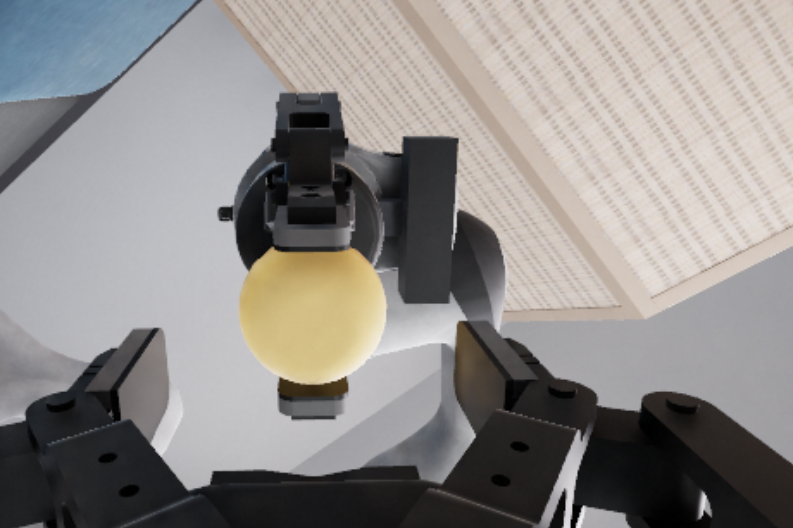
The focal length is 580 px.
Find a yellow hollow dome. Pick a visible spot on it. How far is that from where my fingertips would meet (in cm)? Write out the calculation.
Where the fingertips would meet: at (311, 355), depth ≈ 15.4 cm
Yellow hollow dome: at (302, 325), depth ≈ 16.6 cm
Forward = object depth - fingertip depth = 16.6 - 15.4 = 1.2 cm
Right of the fingertips ≈ -0.3 cm
Down from the fingertips ≈ -0.7 cm
Total distance = √(forward² + right² + down²) = √(1.2² + (-0.3)² + (-0.7)²) = 1.4 cm
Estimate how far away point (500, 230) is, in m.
1.282
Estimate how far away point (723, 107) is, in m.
0.991
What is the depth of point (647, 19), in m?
0.960
